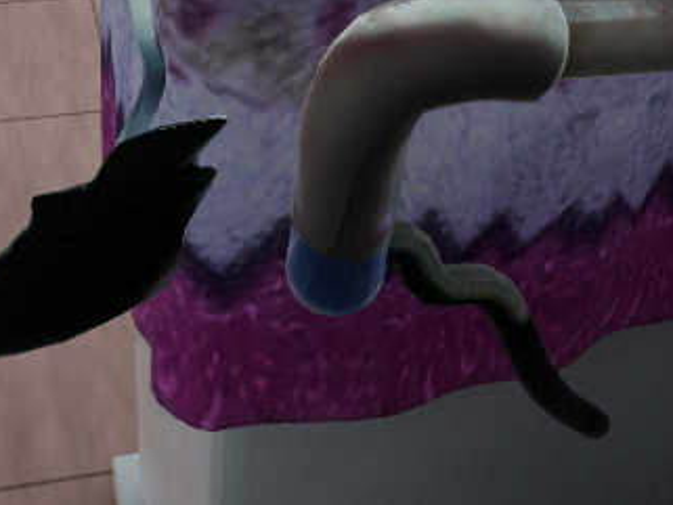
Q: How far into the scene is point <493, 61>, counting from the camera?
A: I'd say 31.0 centimetres.
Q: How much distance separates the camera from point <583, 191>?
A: It's about 61.3 centimetres away.
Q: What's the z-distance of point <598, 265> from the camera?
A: Around 66.4 centimetres.
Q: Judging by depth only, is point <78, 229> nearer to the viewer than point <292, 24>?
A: yes
